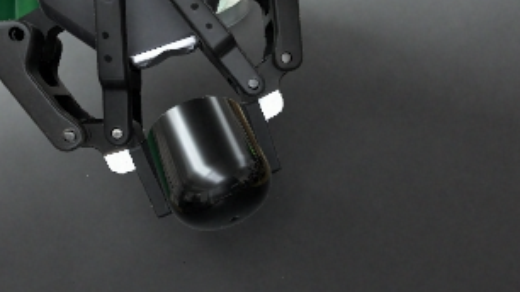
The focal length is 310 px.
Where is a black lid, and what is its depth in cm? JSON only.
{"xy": [208, 174], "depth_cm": 12.6}
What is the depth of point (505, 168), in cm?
16.8
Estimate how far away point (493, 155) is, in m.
0.175
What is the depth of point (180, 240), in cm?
17.5
